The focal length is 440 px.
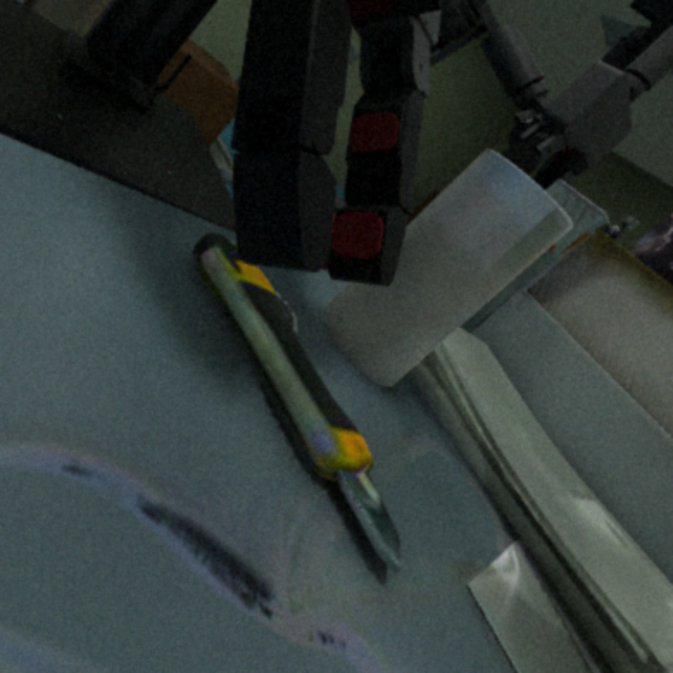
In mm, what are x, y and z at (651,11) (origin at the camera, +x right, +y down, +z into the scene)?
(492, -508, 576)

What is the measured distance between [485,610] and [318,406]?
134mm

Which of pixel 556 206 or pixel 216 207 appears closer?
pixel 556 206

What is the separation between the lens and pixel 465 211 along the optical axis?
0.30 meters

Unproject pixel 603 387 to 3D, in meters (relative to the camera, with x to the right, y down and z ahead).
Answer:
(0.279, 0.035, 0.512)

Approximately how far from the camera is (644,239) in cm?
105.8

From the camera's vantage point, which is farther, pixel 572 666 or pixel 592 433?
pixel 592 433

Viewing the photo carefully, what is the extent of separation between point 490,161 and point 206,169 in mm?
713

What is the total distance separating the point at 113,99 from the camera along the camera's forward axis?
0.72 metres

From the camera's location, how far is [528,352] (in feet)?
1.82

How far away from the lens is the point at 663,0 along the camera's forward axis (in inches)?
21.55

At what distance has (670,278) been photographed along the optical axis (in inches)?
43.60

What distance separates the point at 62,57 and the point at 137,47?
139 millimetres

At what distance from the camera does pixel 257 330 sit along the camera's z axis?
24.3 centimetres

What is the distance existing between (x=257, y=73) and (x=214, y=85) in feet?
5.30

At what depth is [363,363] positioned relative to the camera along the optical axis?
0.34m

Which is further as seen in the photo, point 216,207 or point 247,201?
point 216,207
